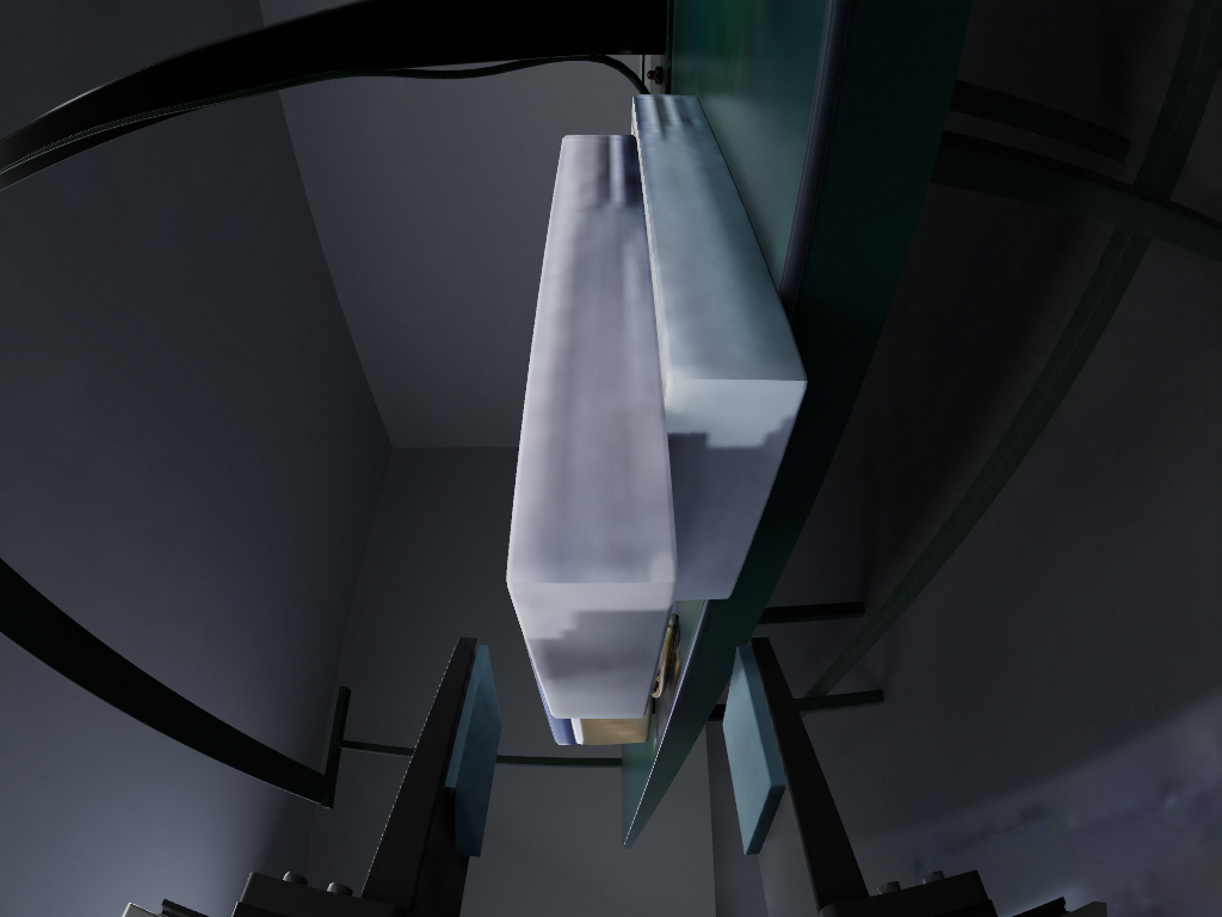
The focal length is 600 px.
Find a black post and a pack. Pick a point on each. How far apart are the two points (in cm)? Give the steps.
Black post: at (127, 102), depth ≈ 32.0 cm
Pack: at (591, 570), depth ≈ 10.2 cm
Gap in the image plane ≈ 51.5 cm
Depth gap = 32.0 - 10.2 = 21.8 cm
Total distance = √(gap in the image plane² + depth gap²) = √(51.5² + 21.8²) = 55.9 cm
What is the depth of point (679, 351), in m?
0.124
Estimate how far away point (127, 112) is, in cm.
32.7
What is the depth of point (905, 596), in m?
1.037
